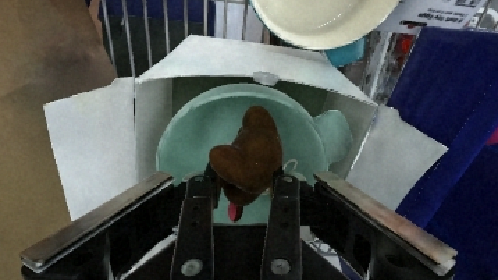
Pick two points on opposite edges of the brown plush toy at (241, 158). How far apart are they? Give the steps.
Physical size ≈ 3.6 cm
Endpoints: (225, 143), (271, 186)
Size in pixels = √((271 - 225)² + (186 - 143)²) = 63 px
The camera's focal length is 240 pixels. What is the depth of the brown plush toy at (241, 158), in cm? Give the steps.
Distance from the camera = focal length × physical size / size in pixels = 240 × 3.6 / 63 = 13.7 cm
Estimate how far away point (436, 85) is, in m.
0.207
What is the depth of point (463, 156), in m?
0.163
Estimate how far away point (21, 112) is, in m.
0.172
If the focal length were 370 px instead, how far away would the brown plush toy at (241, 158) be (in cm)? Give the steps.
Distance from the camera = focal length × physical size / size in pixels = 370 × 3.6 / 63 = 21.1 cm
